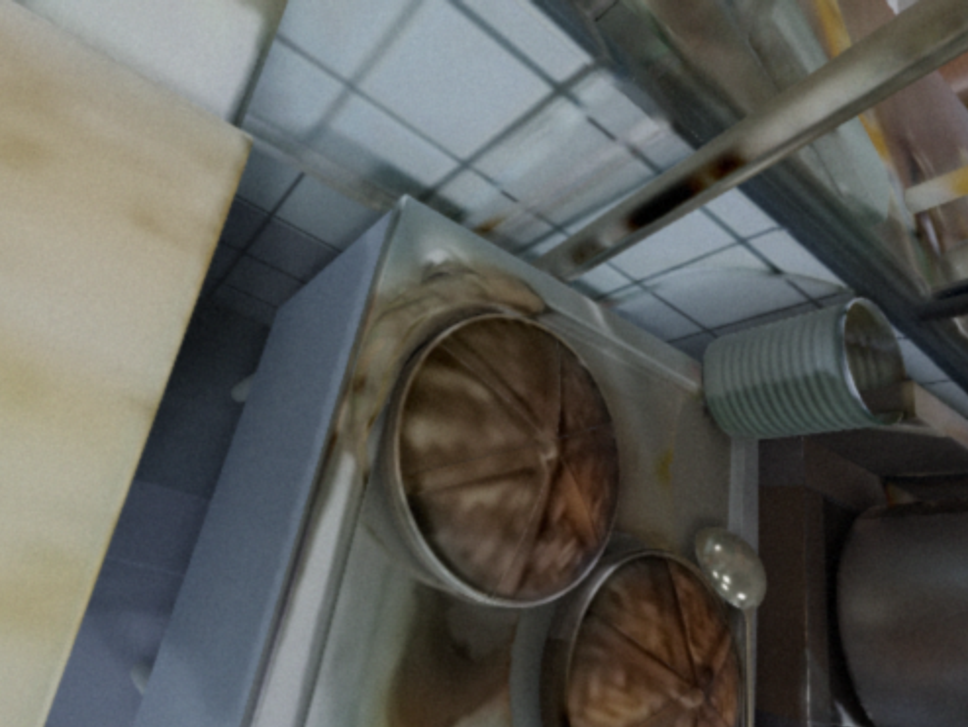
how wide the green tin can at column 790, row 365 is?
Answer:
The true width of the green tin can at column 790, row 365 is 14.7 cm.
What's the range from the camera to the beige rag at column 520, row 300?
Answer:
From the viewpoint of this photo, the beige rag at column 520, row 300 is 67.3 cm away.
